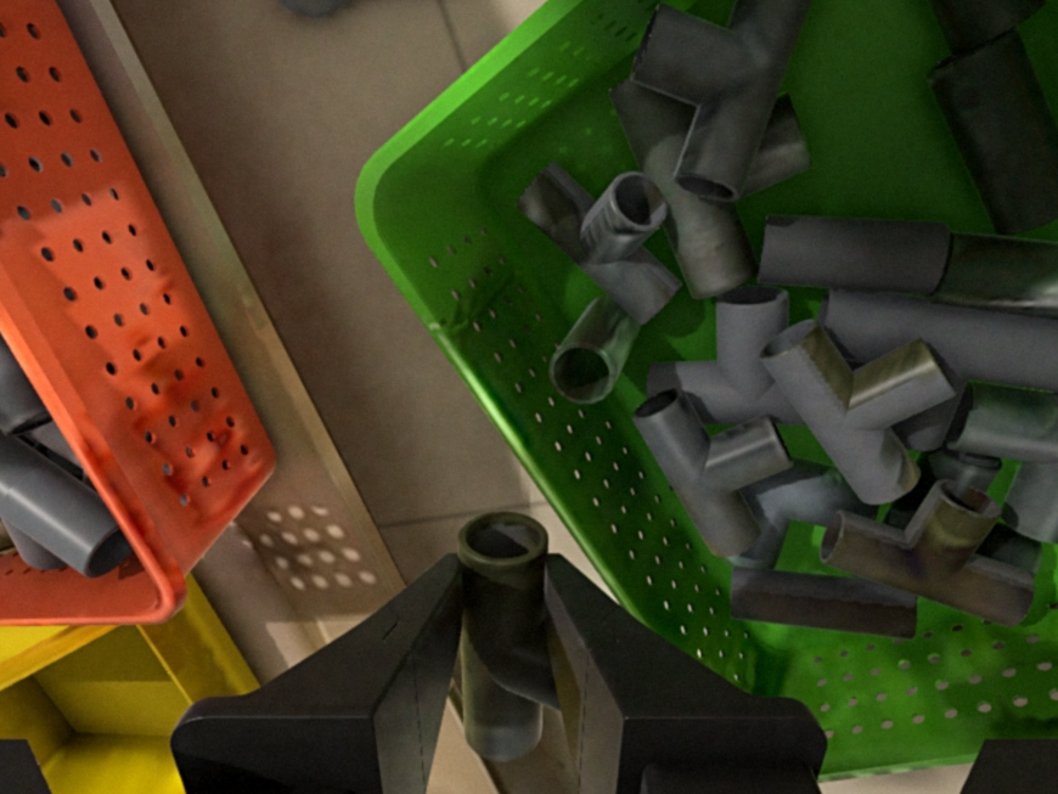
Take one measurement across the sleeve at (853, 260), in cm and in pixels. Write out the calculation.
True size ~ 2.3 cm
Endpoints: (852, 289), (855, 217)
Size in pixels = sqrt((855 - 852)**2 + (289 - 217)**2) = 72 px
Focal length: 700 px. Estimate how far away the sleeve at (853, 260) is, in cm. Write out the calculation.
Distance = focal length * true size / size in pixels = 700 * 2.3 / 72 = 22.4 cm
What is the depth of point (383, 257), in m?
0.223
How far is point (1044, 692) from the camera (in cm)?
24.1
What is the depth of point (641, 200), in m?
0.242
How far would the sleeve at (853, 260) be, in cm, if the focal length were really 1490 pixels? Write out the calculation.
Distance = focal length * true size / size in pixels = 1490 * 2.3 / 72 = 47.6 cm
